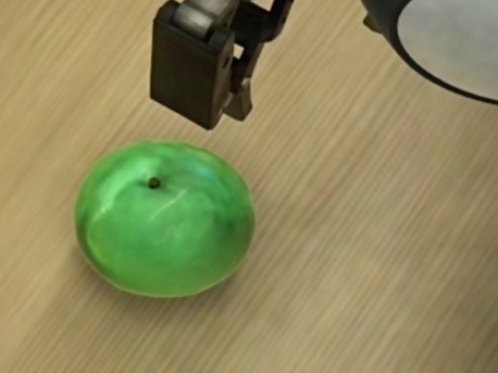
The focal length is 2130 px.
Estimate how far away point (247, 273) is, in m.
1.022
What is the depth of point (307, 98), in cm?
105.9
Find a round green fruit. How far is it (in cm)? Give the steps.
Pixel: (193, 218)
Edge pixels: (72, 218), (255, 218)
Span in the image = 255 − 72 = 183 px
True span ≈ 8.3 cm
Depth = focal length × true span / span in the image = 2130 × 8.3 / 183 = 96.6 cm
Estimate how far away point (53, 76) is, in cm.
106.4
